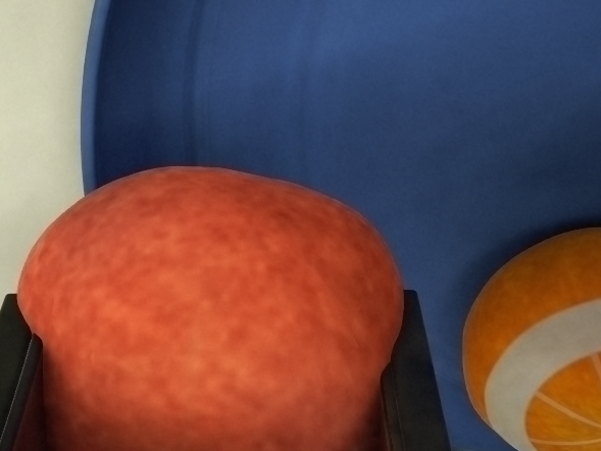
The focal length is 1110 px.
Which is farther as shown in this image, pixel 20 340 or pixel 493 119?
pixel 493 119

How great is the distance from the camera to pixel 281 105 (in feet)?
0.754

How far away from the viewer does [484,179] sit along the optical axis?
238mm

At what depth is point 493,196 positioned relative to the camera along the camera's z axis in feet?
0.790

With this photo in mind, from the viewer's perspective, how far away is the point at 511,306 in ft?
0.742

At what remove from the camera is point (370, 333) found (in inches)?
5.37

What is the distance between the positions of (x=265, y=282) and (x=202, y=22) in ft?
0.309

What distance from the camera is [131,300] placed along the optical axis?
0.441ft

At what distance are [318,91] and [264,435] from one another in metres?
0.112

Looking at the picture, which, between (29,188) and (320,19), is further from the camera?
(29,188)

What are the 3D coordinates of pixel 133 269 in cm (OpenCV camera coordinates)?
(-2.1, 0.5, 13.6)

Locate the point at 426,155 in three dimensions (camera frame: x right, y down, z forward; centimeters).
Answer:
(2.6, -1.5, 23.5)

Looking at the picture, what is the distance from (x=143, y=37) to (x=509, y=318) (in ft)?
0.300

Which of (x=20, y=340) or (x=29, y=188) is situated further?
(x=29, y=188)

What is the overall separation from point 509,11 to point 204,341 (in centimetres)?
11.7

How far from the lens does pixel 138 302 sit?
5.27 inches

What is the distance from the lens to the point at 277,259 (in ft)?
0.443
